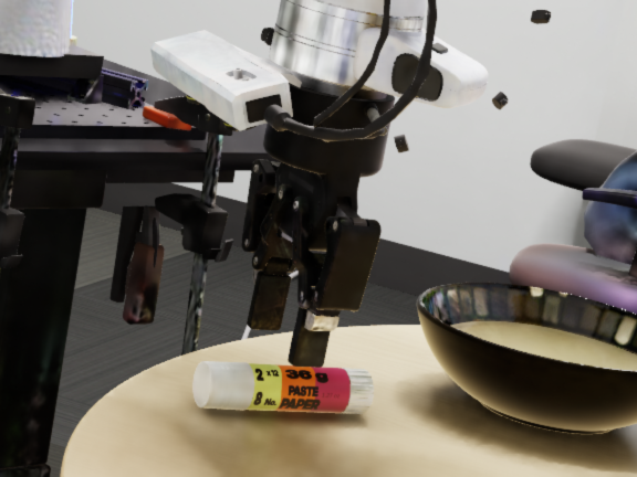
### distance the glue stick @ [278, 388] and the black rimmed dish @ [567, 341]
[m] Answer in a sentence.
The direct distance between the glue stick @ [278, 388] and the black rimmed dish @ [567, 341] works out to 0.29 metres.

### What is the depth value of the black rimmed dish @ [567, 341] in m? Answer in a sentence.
The black rimmed dish @ [567, 341] sits 1.57 metres from the camera.

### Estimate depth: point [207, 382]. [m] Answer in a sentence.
The estimated depth of point [207, 382] from the camera is 1.36 metres.

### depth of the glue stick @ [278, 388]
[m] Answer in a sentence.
The glue stick @ [278, 388] appears at a camera distance of 1.37 metres.

